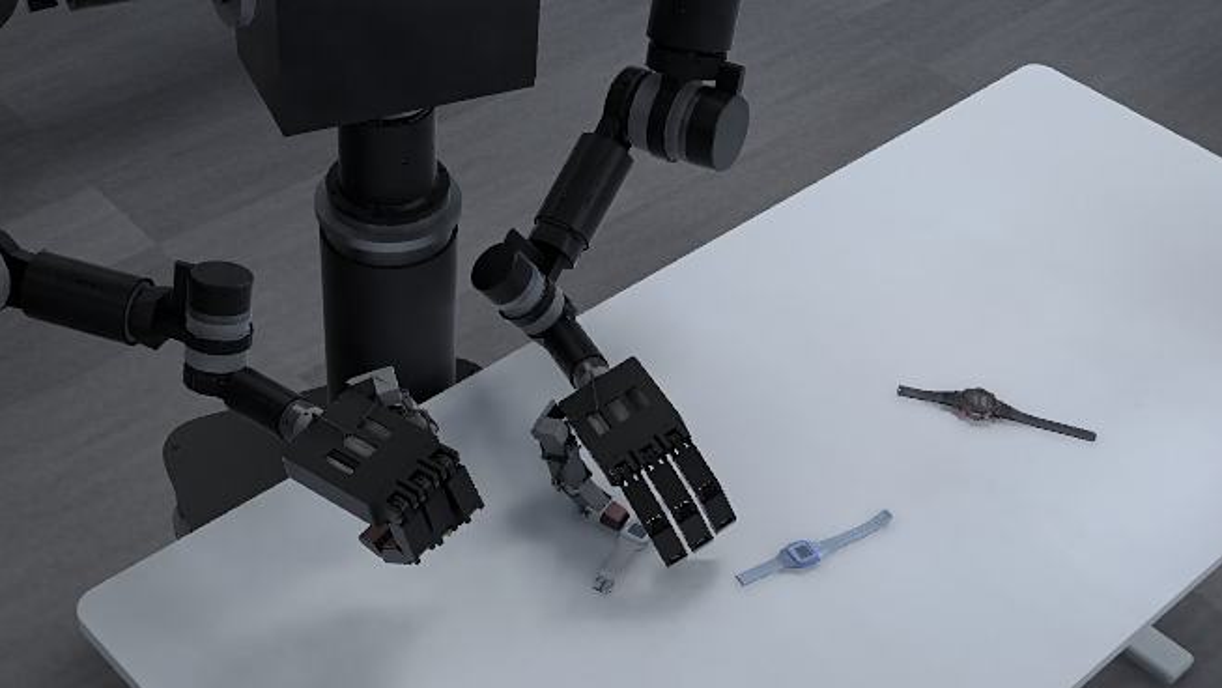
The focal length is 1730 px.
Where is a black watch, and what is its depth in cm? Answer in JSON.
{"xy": [991, 406], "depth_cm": 219.1}
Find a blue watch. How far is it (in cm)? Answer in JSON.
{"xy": [802, 556], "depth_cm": 199.9}
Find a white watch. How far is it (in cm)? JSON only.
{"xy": [634, 530], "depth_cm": 201.7}
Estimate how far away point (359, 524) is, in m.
2.021
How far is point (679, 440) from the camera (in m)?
1.902
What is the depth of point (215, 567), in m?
1.965
